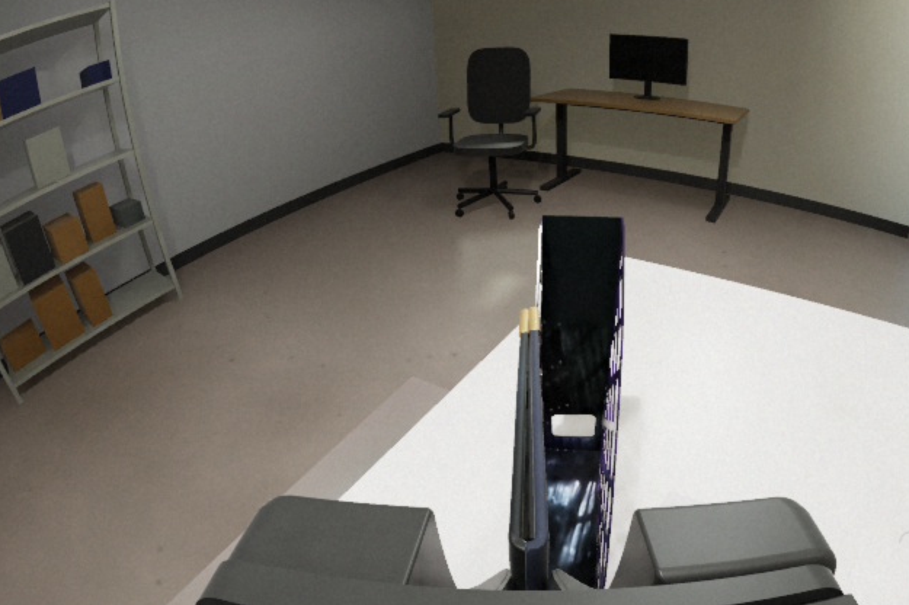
Q1. Pixel (480, 549), left or right of the fingertips, and how much?
A) left 5 cm
B) right 5 cm
A1. A

Q2. How much lateral travel brings the tool tip in line with pixel (613, 256)?
A) right 7 cm
B) left 7 cm
A2. A

Q3. How far the fingers are from the black notebook near (528, 384)?
A) 8 cm
B) 18 cm
C) 38 cm
A3. A

Q4. Need depth of pixel (480, 549) from the camera.
A) 48 cm
B) 14 cm
C) 26 cm
D) 89 cm
A4. A

Q5. how far pixel (592, 322) from gripper fingers
A) 58 cm
B) 37 cm
A5. B

Q6. Suppose you drive the end effector forward by 40 cm. Would you still come up short of pixel (613, 256)?
A) No
B) Yes
A6. A

